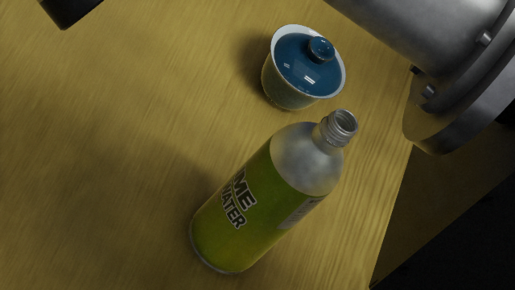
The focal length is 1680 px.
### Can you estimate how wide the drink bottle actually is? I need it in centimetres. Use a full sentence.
Measured across, the drink bottle comes to 7 centimetres.

